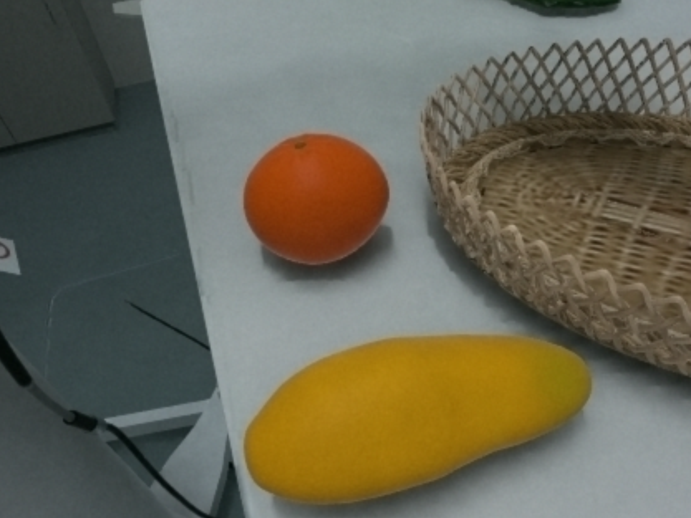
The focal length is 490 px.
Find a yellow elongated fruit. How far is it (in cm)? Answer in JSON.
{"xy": [436, 386], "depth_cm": 16.7}
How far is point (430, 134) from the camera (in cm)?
29.2
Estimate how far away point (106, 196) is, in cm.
176.2
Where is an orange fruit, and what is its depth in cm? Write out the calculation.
Location: (330, 192)
Edges: (266, 246), (364, 149)
Apparent size = √((364 − 266)² + (246 − 149)²) = 138 px
Real size ≈ 7.4 cm
Depth = focal length × real size ÷ apparent size = 490 × 7.4 ÷ 138 = 26.3 cm
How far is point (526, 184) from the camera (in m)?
0.316
